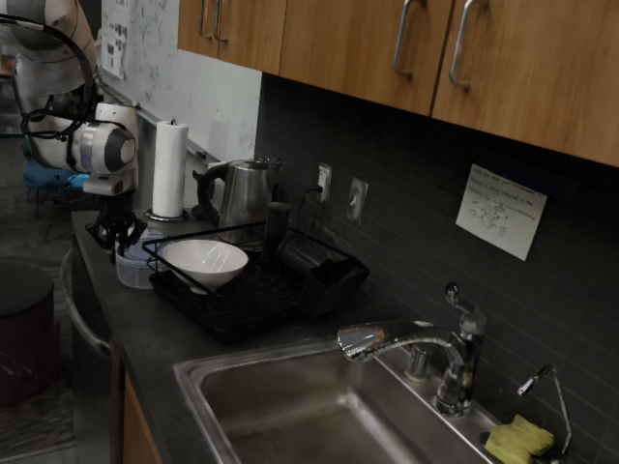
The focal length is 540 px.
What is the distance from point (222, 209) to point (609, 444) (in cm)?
106.5

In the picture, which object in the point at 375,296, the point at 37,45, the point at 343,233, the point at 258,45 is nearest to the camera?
the point at 37,45

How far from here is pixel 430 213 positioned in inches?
45.66

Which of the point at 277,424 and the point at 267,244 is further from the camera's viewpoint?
the point at 267,244

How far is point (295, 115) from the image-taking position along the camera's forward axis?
5.376 feet

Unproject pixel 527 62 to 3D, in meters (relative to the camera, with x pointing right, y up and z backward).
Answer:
(0.241, 0.188, -0.598)

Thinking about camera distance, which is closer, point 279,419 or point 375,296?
point 279,419

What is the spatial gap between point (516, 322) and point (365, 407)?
1.164 ft

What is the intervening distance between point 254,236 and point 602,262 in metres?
0.91

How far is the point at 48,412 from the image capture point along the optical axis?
2050 millimetres

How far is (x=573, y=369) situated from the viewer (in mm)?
893

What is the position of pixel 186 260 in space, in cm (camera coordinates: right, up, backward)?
(-27.3, -6.3, -119.9)

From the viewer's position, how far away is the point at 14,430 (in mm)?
1922

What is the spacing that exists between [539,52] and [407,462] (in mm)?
748

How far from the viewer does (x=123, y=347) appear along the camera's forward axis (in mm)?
1022

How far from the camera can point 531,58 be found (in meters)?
0.59

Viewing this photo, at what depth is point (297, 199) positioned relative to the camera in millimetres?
1657
